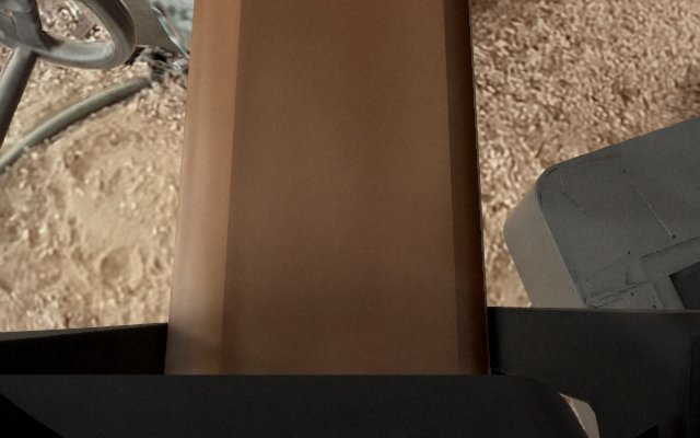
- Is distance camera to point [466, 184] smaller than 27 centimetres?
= yes
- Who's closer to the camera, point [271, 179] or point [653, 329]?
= point [653, 329]
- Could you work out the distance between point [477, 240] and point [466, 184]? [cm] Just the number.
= 0.9
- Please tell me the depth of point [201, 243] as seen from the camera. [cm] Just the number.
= 11.8
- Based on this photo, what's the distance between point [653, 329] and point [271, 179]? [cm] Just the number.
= 6.9
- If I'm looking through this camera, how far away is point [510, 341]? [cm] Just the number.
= 10.5
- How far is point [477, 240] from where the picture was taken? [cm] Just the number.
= 11.7
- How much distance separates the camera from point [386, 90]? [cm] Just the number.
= 12.1
